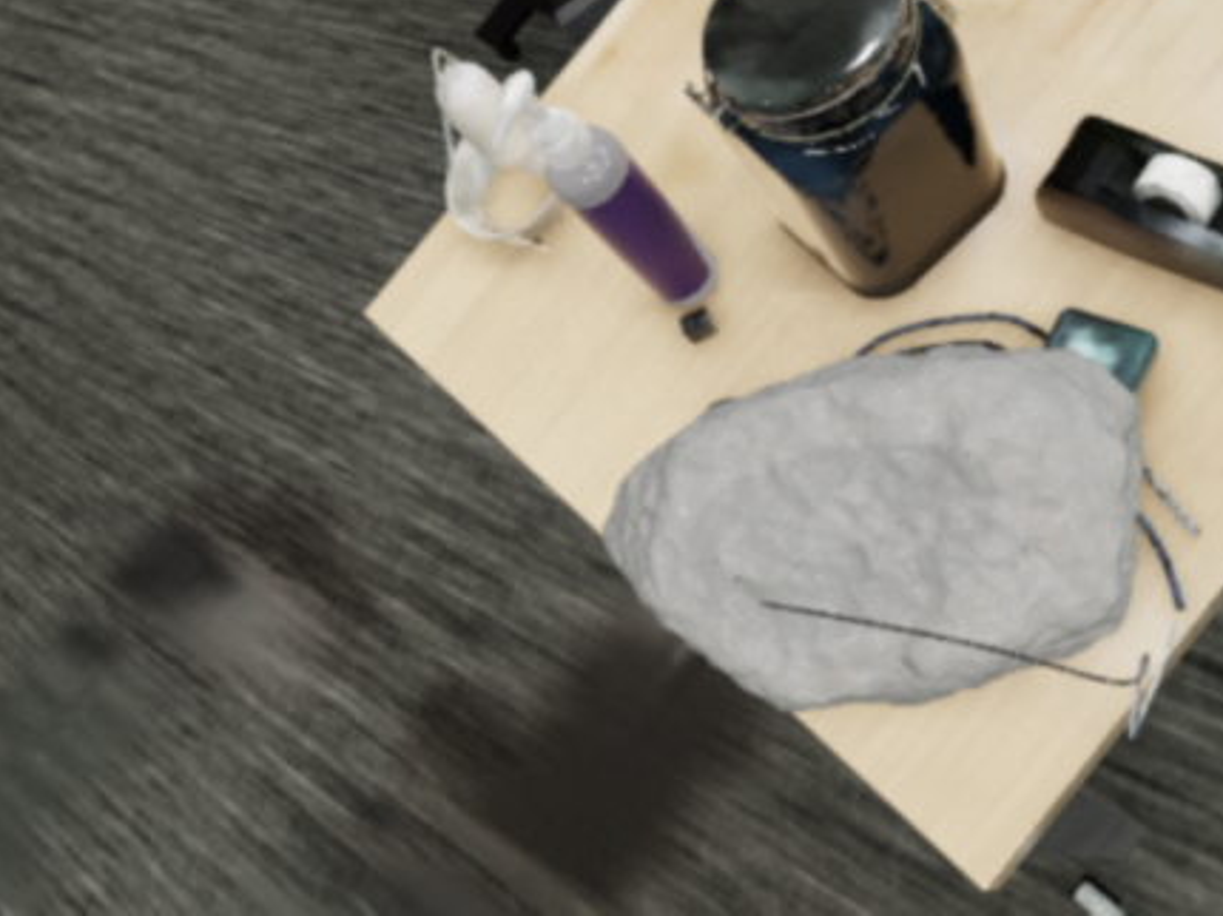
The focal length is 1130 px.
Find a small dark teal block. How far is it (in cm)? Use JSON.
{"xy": [1090, 337], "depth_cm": 59.8}
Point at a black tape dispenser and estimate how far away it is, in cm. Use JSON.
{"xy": [1170, 194], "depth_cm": 58.0}
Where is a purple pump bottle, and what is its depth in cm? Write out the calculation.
Position in the image: (590, 192)
Opposite edges: (605, 247), (662, 195)
Span in pixels = √((662 − 605)² + (247 − 195)²) = 77 px
Real span ≈ 4.5 cm
Distance = focal length × real span ÷ span in pixels = 1130 × 4.5 ÷ 77 = 66.0 cm
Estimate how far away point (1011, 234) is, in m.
0.667
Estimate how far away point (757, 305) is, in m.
0.721
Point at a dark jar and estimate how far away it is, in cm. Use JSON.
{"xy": [792, 75], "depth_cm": 54.6}
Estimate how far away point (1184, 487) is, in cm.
57.8
